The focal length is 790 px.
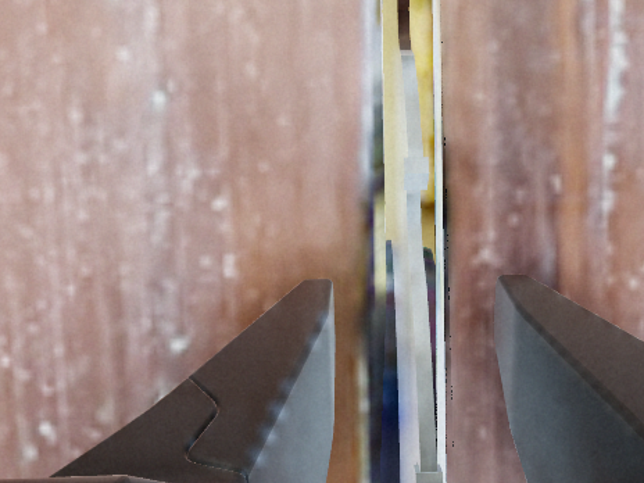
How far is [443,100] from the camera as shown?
0.116 metres

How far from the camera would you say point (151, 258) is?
0.405 feet

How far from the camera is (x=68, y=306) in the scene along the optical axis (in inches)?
4.95

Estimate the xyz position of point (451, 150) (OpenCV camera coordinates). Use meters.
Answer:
(0.020, -0.014, 0.117)

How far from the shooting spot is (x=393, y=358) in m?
0.202

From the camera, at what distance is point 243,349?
8.6cm

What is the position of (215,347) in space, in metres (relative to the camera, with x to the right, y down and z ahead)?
(-0.016, 0.016, 0.125)

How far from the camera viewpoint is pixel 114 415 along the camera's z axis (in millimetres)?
128

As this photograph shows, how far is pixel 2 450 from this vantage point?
0.131 m

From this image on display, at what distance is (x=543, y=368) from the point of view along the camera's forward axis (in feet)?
0.287

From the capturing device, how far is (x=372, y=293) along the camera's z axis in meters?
0.122
